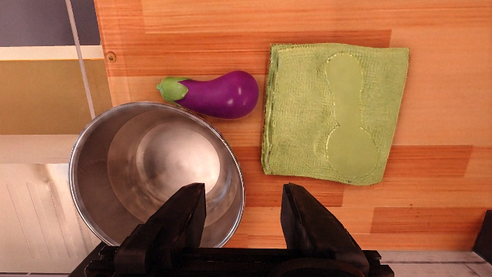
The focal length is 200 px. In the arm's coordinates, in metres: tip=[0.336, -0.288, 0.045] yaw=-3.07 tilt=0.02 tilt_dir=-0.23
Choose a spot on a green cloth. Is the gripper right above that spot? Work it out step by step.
Green cloth: at (310, 98)
Where the gripper would land: (244, 182)
Offset right in the image ≈ 0.050 m
Offset up in the image ≈ 0.052 m
Image right, in the arm's axes = (cos(yaw), sin(yaw)) = (cos(-3.07), sin(-3.07)) = (-0.997, -0.072)
Image up, in the arm's axes = (-sin(yaw), cos(yaw)) = (0.072, -0.997)
Move = offset right × image right + offset up × image up = 0.050 × (-0.997, -0.072) + 0.052 × (0.072, -0.997) = (-0.046, -0.055) m
Target = tip + move = (0.336, -0.288) + (-0.046, -0.055) = (0.290, -0.343) m
Distance to move = √((-0.046)² + (-0.055)²) = 0.072 m
Lined up (within 0.02 m)? 0.072 ≥ 0.02, so no
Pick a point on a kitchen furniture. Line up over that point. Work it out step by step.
Kitchen furniture: at (12, 51)
Where the gripper would land: (244, 182)
Offset right in the image ≈ -0.274 m
Offset up in the image ≈ 0.099 m
Image right, in the arm's axes = (cos(yaw), sin(yaw)) = (cos(-3.07), sin(-3.07)) = (-0.997, -0.072)
Image up, in the arm's axes = (-sin(yaw), cos(yaw)) = (0.072, -0.997)
Move = offset right × image right + offset up × image up = -0.274 × (-0.997, -0.072) + 0.099 × (0.072, -0.997) = (0.280, -0.079) m
Target = tip + move = (0.336, -0.288) + (0.280, -0.079) = (0.616, -0.367) m
Distance to move = √(0.280² + (-0.079)²) = 0.291 m
Lined up before moving (within 0.02 m)? 0.291 ≥ 0.02, so no
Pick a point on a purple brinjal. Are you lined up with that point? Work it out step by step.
Purple brinjal: at (240, 89)
Where the gripper would land: (244, 182)
Offset right in the image ≈ -0.004 m
Offset up in the image ≈ 0.058 m
Image right, in the arm's axes = (cos(yaw), sin(yaw)) = (cos(-3.07), sin(-3.07)) = (-0.997, -0.072)
Image up, in the arm's axes = (-sin(yaw), cos(yaw)) = (0.072, -0.997)
Move = offset right × image right + offset up × image up = -0.004 × (-0.997, -0.072) + 0.058 × (0.072, -0.997) = (0.008, -0.058) m
Target = tip + move = (0.336, -0.288) + (0.008, -0.058) = (0.344, -0.346) m
Distance to move = √(0.008² + (-0.058)²) = 0.059 m
Lined up (within 0.02 m)? 0.059 ≥ 0.02, so no
